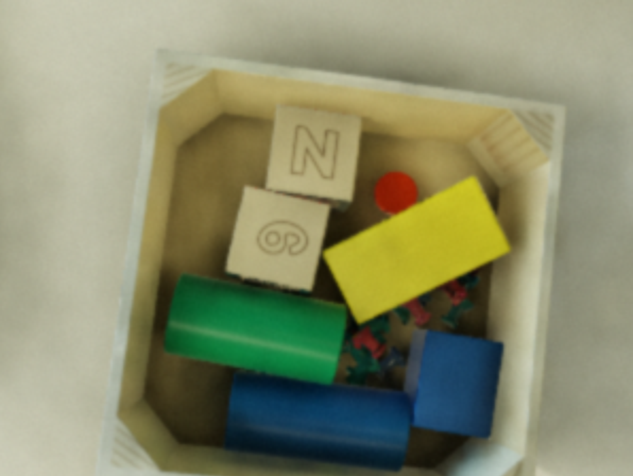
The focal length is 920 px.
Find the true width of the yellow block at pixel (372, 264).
Approx. 3 cm.
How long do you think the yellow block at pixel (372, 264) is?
Approx. 6 cm.
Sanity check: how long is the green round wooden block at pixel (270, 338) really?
Approx. 6 cm.
